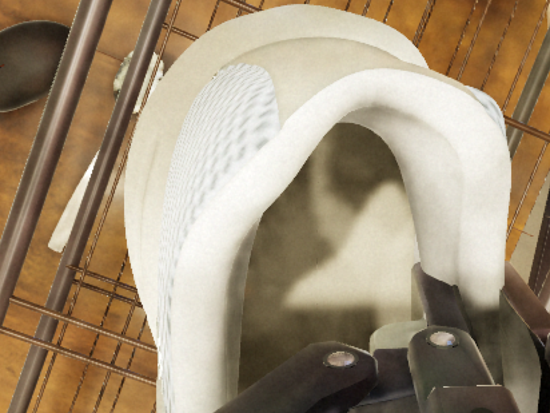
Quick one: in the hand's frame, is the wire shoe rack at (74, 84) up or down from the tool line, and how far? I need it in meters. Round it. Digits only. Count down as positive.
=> -0.02
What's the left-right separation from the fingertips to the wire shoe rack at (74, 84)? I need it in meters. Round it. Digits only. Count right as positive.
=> -0.15
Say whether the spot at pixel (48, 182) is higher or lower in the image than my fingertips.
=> higher
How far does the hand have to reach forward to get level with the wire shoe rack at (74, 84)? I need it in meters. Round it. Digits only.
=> 0.22
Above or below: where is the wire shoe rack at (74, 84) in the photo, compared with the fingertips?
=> above
